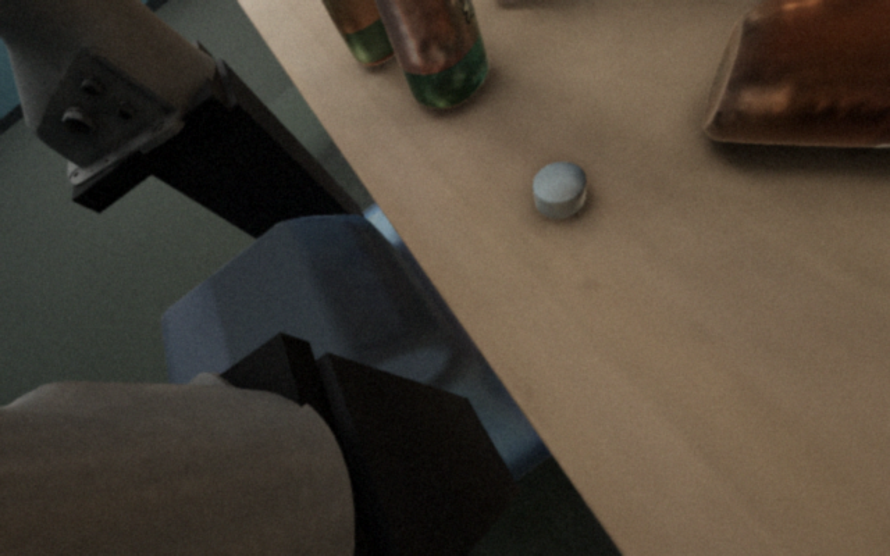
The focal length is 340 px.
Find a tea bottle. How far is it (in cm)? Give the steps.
Pixel: (437, 50)
Endpoints: (397, 59), (481, 31)
Size in the image = √((481 - 397)² + (59 - 31)²) = 89 px
Physical size ≈ 6.3 cm
Distance = focal length · physical size / size in the image = 340 · 6.3 / 89 = 24.1 cm
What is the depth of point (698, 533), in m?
0.13
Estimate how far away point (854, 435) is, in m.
0.13
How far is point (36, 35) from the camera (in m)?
0.31
